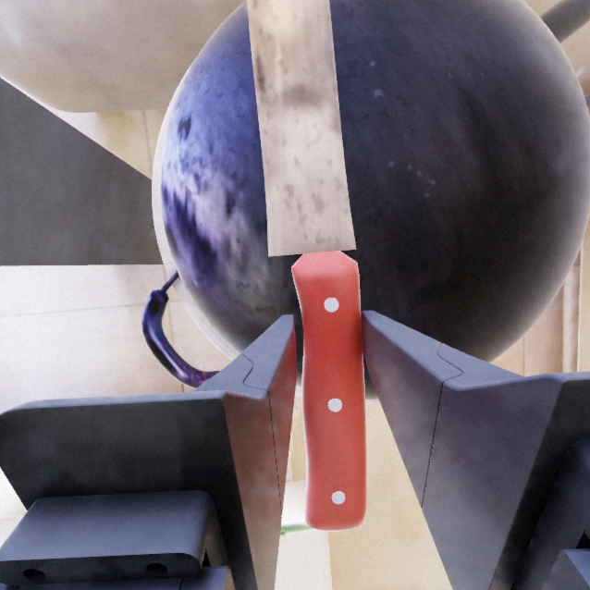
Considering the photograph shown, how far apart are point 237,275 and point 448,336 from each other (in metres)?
0.14

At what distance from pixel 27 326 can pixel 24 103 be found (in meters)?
0.57

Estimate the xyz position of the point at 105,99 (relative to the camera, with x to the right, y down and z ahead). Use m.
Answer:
(-0.299, -0.309, 0.486)

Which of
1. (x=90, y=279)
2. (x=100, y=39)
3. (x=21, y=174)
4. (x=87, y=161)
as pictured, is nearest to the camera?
(x=21, y=174)

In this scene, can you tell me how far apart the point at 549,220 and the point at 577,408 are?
0.20m

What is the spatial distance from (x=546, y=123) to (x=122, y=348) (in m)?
0.75

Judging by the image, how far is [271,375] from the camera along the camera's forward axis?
6.3 cm

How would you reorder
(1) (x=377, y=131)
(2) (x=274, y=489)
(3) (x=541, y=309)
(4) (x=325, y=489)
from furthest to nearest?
(3) (x=541, y=309) → (1) (x=377, y=131) → (4) (x=325, y=489) → (2) (x=274, y=489)

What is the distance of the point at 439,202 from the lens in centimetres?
16.8

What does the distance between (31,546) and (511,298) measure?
23.4 centimetres

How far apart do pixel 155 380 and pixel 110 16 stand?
610 millimetres

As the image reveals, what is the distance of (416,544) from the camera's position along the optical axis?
2.510ft

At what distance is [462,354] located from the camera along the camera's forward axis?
6.8 centimetres

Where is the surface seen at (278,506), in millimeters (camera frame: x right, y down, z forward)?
(-4, 47, 68)

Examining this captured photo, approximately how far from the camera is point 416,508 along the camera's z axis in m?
0.76

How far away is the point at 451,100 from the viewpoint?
0.539ft

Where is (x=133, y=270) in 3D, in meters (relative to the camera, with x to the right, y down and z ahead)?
(-0.343, -0.052, 0.653)

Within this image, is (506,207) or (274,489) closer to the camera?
(274,489)

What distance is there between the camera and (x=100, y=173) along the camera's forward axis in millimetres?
360

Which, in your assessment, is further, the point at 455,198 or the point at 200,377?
the point at 200,377

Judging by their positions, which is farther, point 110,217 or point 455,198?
point 110,217

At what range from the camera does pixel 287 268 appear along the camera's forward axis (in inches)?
7.18

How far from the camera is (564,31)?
0.25m
